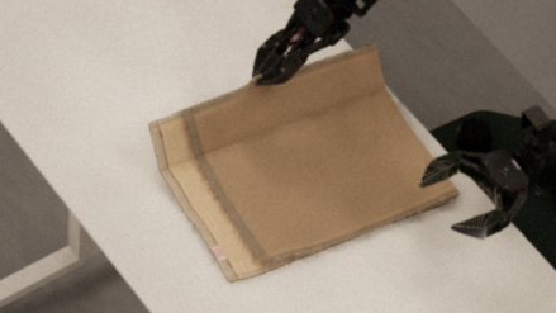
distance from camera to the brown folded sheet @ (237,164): 4.4 m
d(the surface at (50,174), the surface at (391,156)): 0.6 m
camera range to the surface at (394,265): 4.3 m
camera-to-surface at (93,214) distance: 4.3 m
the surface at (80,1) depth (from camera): 4.6 m
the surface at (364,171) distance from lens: 4.4 m
